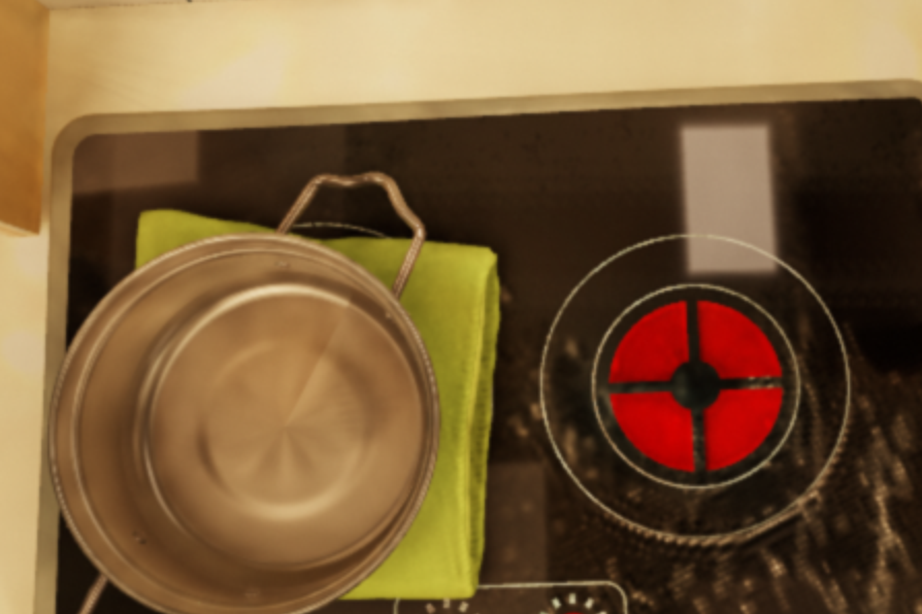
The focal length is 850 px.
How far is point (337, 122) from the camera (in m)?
0.262
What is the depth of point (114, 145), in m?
0.264
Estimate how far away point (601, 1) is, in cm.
26.8
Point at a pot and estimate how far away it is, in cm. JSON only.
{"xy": [258, 466], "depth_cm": 23.8}
